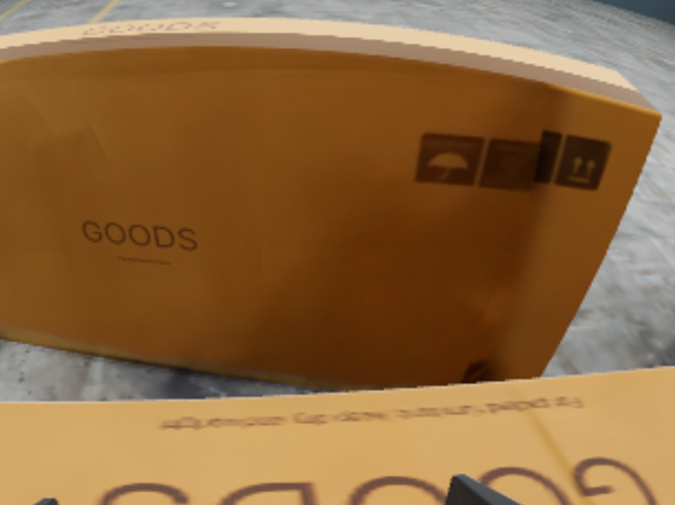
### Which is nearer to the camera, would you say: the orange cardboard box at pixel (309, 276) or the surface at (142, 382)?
the orange cardboard box at pixel (309, 276)

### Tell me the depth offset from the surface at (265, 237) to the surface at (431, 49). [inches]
-5.9 inches

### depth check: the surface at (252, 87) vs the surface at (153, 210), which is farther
the surface at (153, 210)

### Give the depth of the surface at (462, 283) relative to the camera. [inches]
35.3 inches

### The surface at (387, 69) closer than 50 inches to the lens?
yes

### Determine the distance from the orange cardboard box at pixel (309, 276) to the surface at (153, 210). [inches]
11.6 inches

